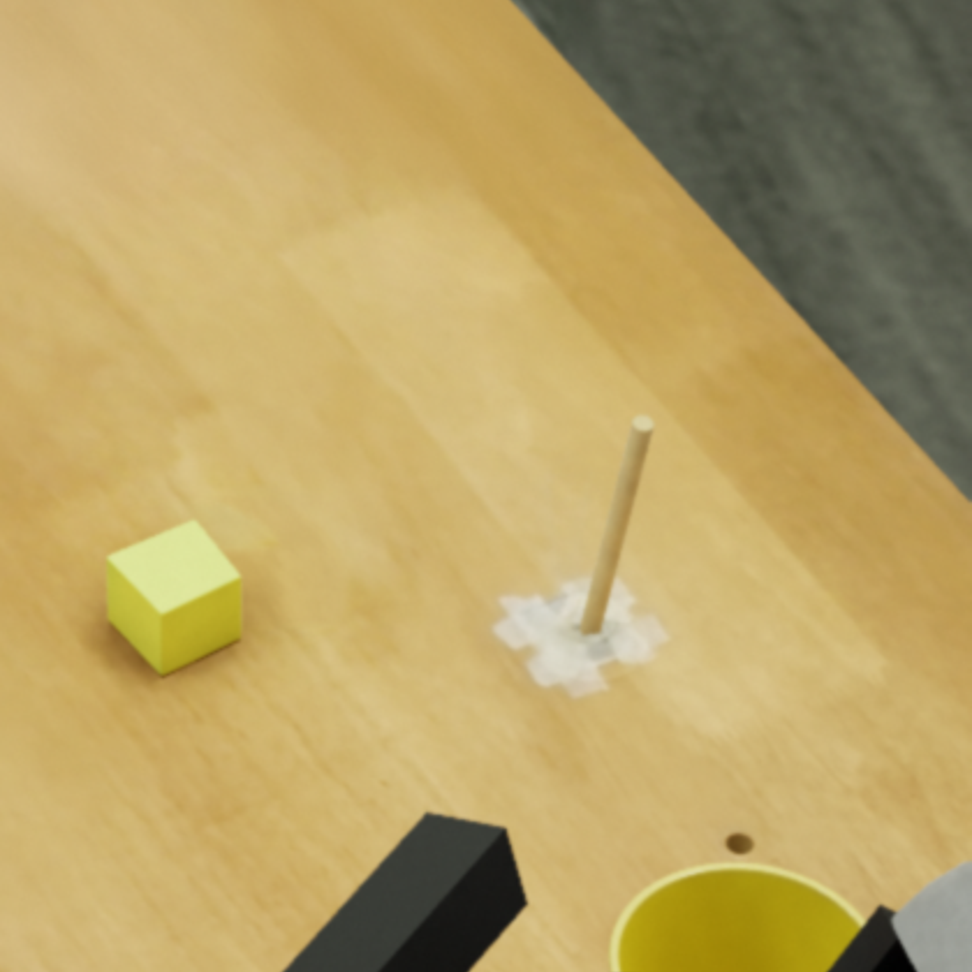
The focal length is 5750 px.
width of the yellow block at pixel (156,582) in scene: 0.04m
